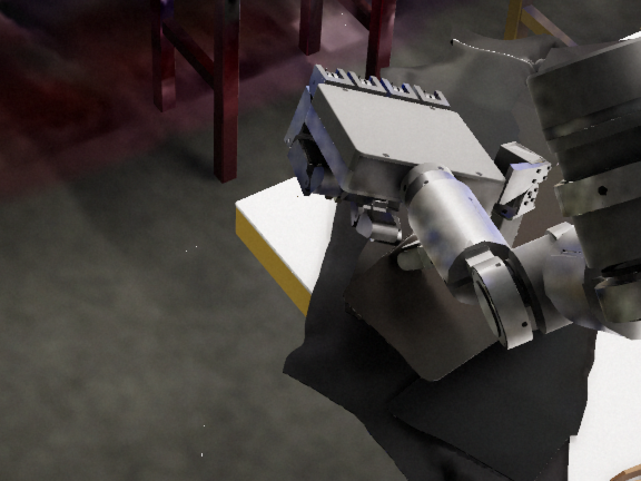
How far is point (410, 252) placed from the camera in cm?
135.7

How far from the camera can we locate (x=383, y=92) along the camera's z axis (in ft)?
4.327

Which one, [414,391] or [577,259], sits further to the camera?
[414,391]

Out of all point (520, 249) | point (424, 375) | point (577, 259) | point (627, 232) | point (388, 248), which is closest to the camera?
point (627, 232)

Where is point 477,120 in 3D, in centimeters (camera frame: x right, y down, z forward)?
(14.9, -11.3, 158.3)

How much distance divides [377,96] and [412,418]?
0.856 ft

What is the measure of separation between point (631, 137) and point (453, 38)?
86.0 centimetres

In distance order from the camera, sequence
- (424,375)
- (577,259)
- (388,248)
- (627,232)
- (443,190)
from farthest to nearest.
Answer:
(388,248) → (424,375) → (443,190) → (577,259) → (627,232)

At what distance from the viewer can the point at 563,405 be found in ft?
4.485

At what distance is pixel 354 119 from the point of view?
4.112 feet

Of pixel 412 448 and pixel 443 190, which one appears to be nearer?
pixel 443 190

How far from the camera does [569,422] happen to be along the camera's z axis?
53.47 inches

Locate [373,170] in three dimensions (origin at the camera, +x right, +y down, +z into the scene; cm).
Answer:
(3.8, -5.0, 121.1)

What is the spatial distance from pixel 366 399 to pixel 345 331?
0.069m

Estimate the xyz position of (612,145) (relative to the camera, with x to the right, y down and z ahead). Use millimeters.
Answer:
(145, -47, 833)

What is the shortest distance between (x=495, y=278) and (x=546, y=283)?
0.053 m

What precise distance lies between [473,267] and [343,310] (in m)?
0.341

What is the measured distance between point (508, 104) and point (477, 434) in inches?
15.55

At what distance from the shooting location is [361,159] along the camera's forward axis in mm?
1204

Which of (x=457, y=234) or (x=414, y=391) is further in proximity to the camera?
(x=414, y=391)

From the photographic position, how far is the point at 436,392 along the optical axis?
53.57 inches

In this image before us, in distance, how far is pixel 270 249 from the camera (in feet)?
4.899

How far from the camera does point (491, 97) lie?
5.285 ft
